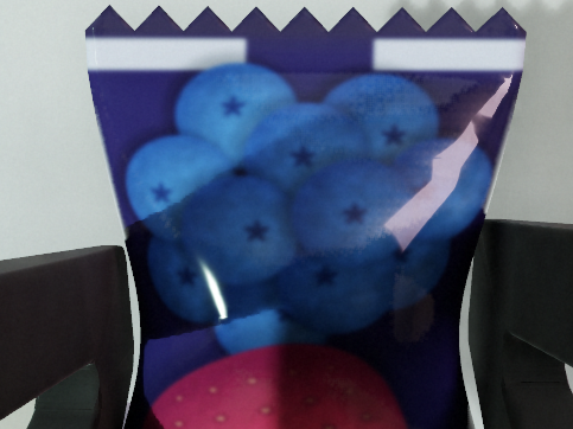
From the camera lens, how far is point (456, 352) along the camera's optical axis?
8.0cm

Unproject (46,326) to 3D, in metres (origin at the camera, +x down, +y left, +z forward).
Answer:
(0.008, 0.018, 0.062)

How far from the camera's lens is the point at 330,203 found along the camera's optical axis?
0.074 m

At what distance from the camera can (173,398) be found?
0.258 feet

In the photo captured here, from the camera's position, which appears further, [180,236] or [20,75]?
[20,75]

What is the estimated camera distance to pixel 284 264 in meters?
0.073

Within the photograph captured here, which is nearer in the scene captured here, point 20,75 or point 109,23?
point 109,23

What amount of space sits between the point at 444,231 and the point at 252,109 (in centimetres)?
2.1

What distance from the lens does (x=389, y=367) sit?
0.076 m

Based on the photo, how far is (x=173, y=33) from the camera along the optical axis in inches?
3.02

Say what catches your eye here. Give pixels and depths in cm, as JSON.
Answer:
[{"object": "candy packet", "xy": [322, 315], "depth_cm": 7.4}]

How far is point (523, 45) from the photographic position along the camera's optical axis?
0.075 meters

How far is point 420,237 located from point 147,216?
2.5cm

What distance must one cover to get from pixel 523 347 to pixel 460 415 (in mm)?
11

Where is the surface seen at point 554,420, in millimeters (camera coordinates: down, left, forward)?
(18, -23, 71)

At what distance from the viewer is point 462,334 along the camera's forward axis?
0.475 feet

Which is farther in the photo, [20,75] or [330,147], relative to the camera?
[20,75]
